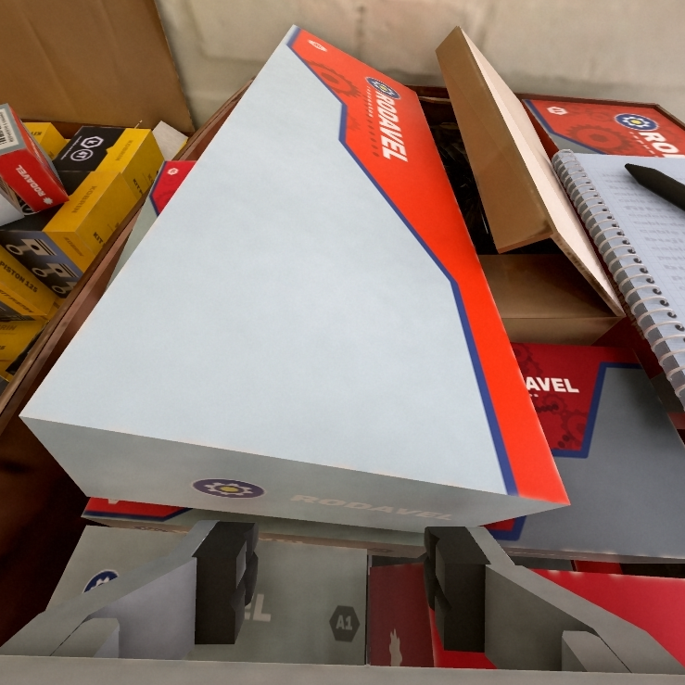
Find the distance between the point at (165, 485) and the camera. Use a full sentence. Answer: Measured from the camera, the point at (165, 485) is 8.3 cm away.
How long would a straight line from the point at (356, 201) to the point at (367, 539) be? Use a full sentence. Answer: The distance from the point at (356, 201) to the point at (367, 539) is 13.7 cm.
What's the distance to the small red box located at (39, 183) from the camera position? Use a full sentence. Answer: Seen from the camera, the small red box located at (39, 183) lies at a depth of 22.0 cm.
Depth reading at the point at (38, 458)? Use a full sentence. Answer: The distance between the camera and the point at (38, 458) comes out to 12.7 cm.
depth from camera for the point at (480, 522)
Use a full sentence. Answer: The depth of the point at (480, 522) is 10.9 cm.
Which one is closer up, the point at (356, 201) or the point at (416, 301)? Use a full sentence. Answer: Of the point at (356, 201) and the point at (416, 301), the shallower in depth is the point at (416, 301).
